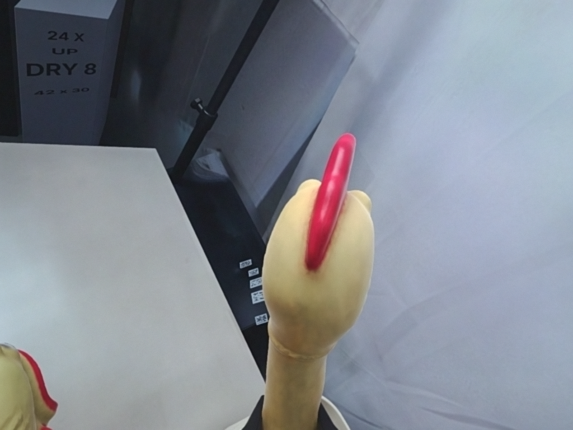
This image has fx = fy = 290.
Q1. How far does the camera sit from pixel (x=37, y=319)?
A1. 31.1 centimetres

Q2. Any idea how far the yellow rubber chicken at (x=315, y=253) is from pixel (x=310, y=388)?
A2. 7.1 centimetres

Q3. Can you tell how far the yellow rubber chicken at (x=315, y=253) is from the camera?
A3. 7.4 centimetres

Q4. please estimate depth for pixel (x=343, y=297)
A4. 8.2 centimetres

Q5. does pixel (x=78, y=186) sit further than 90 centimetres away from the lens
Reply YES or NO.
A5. NO

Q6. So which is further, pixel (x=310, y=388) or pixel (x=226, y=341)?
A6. pixel (x=226, y=341)

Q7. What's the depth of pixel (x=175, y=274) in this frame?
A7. 42.3 centimetres

